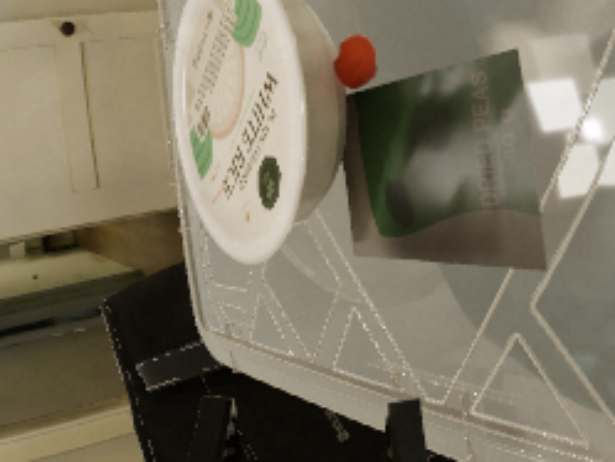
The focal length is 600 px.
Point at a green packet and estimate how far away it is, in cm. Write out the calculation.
Pixel: (463, 147)
Opposite edges: (428, 71), (450, 264)
Size in pixels = sqrt((450 - 428)^2 + (264 - 71)^2) = 194 px
Physical size: about 6.6 cm
Distance from the camera = focal length * physical size / size in pixels = 600 * 6.6 / 194 = 20.4 cm
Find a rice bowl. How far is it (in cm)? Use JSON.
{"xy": [270, 102], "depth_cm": 23.5}
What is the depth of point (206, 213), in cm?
30.0
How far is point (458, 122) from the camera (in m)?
0.187
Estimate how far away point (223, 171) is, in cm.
28.5
